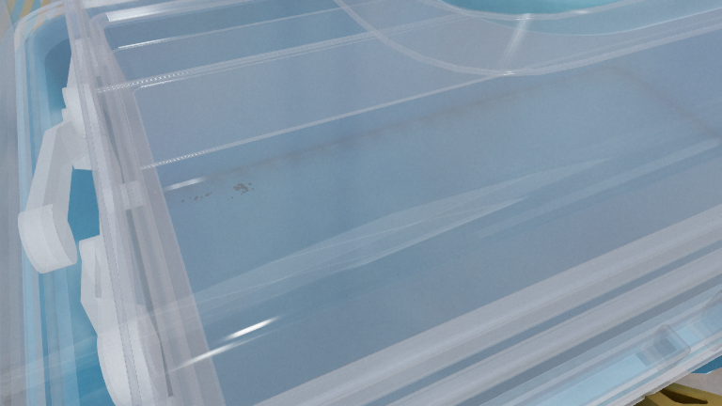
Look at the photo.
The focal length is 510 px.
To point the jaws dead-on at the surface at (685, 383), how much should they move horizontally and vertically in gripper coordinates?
Right: 6.6 inches, down: 4.7 inches.

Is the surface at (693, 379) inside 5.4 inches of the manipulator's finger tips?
No.

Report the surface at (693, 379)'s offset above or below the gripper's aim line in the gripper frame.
Down: 4.7 inches.

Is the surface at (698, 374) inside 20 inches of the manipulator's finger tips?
Yes.

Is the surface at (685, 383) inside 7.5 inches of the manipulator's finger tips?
No.

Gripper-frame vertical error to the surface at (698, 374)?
Down: 4.6 inches.

